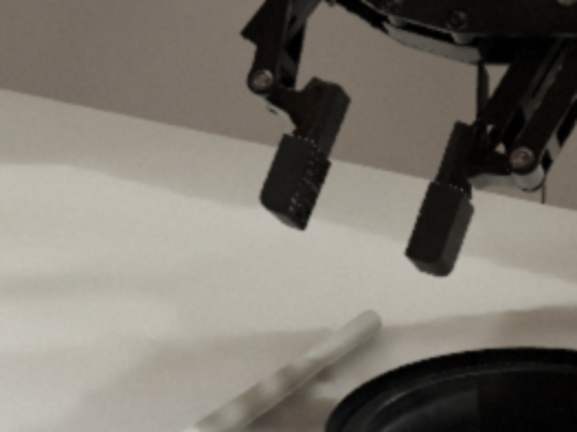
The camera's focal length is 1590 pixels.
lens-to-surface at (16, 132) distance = 31.6 inches.
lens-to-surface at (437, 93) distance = 65.1 inches.
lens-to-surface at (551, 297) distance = 20.7 inches.
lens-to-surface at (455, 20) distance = 14.3 inches.
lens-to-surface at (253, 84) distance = 14.7 inches.
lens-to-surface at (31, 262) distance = 22.5 inches.
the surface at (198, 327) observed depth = 19.6 inches.
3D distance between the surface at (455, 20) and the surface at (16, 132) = 18.7 inches.
